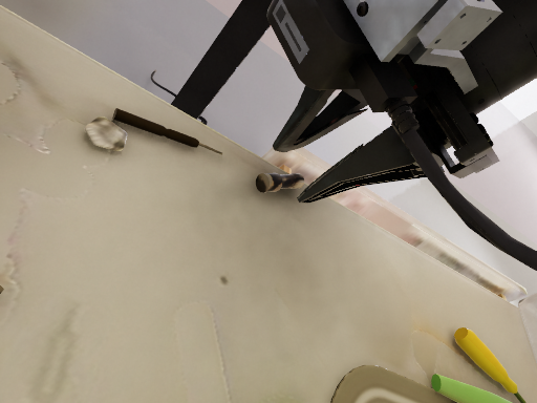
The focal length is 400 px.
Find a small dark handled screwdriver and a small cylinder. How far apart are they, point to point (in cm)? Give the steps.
Small dark handled screwdriver: at (130, 120), depth ≈ 20.8 cm
Small cylinder: at (273, 179), depth ≈ 24.5 cm
Gap across the image ≈ 8.1 cm
Depth gap = 24.5 - 20.8 = 3.7 cm
Distance = √(gap across the image² + depth gap²) = √(8.1² + 3.7²) = 8.9 cm
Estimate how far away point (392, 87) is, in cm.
13.4
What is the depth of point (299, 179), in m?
0.265
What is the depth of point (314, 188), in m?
0.229
